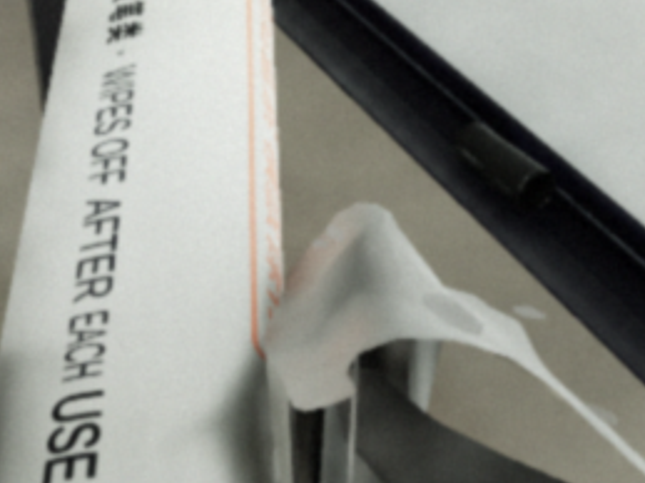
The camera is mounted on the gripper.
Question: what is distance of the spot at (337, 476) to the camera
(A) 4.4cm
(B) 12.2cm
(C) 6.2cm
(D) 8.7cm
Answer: (C)

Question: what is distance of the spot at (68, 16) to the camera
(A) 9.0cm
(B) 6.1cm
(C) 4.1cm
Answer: (A)

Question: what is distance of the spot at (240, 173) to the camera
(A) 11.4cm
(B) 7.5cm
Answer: (B)

